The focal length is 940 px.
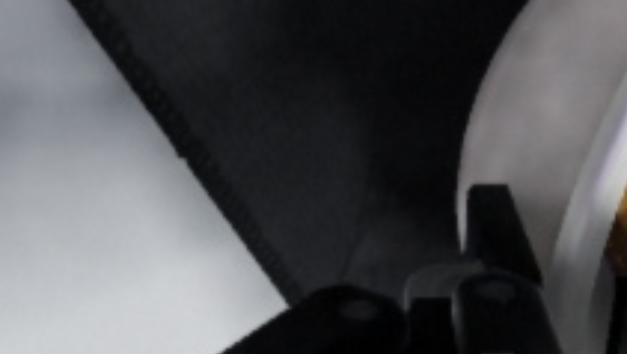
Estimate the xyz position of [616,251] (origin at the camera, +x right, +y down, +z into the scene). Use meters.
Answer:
(0.044, 0.011, 0.136)

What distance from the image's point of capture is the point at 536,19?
0.173 m

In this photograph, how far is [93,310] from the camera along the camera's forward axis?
0.166m

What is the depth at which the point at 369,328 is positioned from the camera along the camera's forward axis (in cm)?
11.2

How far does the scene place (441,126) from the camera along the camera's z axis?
21.2cm

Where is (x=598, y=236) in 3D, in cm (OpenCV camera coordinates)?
(4.1, 0.8, 13.3)

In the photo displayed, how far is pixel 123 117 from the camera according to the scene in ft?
0.524

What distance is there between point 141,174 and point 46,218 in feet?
0.061

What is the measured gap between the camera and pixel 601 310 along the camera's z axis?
0.442 ft

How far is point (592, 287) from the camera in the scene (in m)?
0.137

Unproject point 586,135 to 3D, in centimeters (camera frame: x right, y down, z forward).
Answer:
(4.3, -0.6, 14.6)

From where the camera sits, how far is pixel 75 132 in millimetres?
155

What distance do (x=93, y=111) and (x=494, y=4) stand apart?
9.9cm

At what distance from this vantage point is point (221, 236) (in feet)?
0.595
